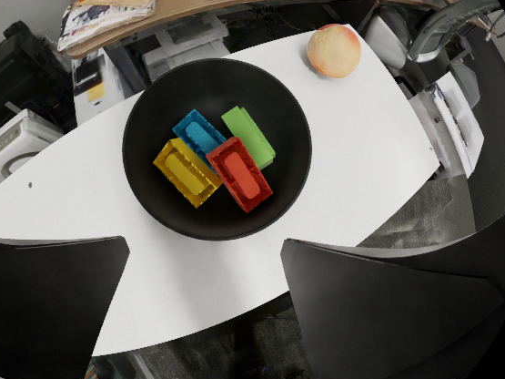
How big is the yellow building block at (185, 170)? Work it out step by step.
Physical size ≈ 6.4 cm
Edge pixels: (163, 148), (210, 195)
Size in pixels = √((210 - 163)² + (195 - 148)²) = 66 px
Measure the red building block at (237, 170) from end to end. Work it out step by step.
Physical size ≈ 6.6 cm
Edge pixels: (220, 144), (260, 203)
Size in pixels = √((260 - 220)² + (203 - 144)²) = 71 px
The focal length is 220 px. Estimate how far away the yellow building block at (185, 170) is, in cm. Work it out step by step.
Distance from the camera = focal length × physical size / size in pixels = 220 × 6.4 / 66 = 21.3 cm
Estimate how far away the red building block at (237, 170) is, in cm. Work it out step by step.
Distance from the camera = focal length × physical size / size in pixels = 220 × 6.6 / 71 = 20.5 cm
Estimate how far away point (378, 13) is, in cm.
62.7
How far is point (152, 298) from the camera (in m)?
0.217
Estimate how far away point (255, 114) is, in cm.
24.4
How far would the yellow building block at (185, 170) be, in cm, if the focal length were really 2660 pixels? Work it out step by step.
Distance from the camera = focal length × physical size / size in pixels = 2660 × 6.4 / 66 = 257.9 cm
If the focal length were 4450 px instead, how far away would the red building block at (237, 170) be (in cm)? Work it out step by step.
Distance from the camera = focal length × physical size / size in pixels = 4450 × 6.6 / 71 = 413.7 cm
